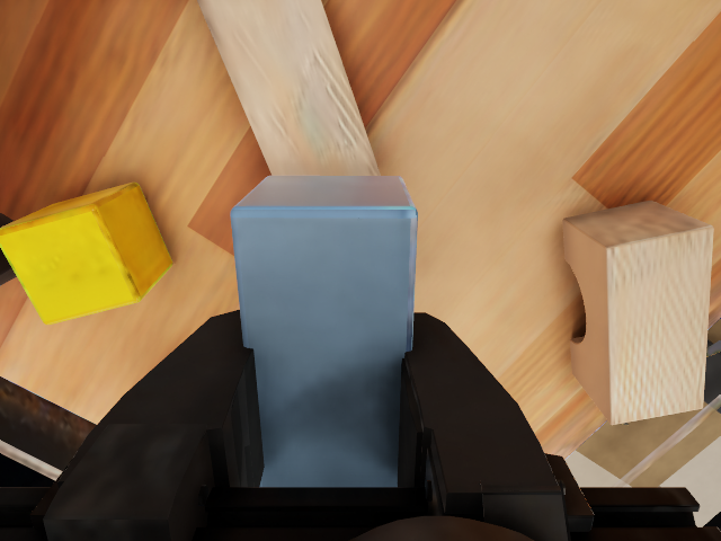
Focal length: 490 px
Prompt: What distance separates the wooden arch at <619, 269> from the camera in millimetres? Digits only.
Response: 132

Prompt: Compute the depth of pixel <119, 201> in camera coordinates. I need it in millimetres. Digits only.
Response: 135

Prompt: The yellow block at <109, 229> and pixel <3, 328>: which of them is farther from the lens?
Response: pixel <3, 328>

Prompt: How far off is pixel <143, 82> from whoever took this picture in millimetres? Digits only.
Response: 139

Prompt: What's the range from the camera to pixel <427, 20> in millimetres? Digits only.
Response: 135

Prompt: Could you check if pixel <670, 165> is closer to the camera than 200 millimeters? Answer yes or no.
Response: yes

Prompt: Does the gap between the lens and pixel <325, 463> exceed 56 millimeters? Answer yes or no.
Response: yes

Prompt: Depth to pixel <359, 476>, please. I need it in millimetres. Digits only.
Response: 92

